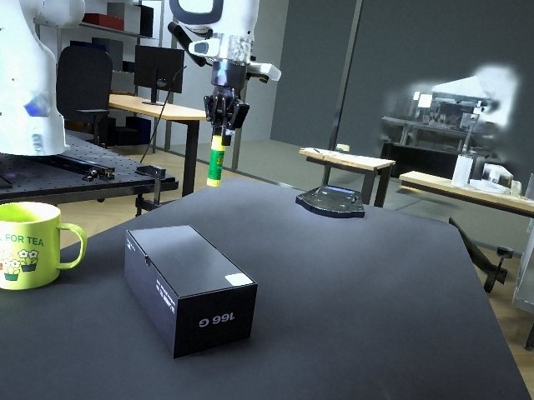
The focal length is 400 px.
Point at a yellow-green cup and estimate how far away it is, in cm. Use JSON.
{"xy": [34, 232], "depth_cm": 51.2}
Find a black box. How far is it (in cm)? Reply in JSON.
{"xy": [216, 328], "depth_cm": 46.1}
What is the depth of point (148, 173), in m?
1.047
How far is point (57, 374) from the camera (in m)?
0.397
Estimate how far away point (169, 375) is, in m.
0.416
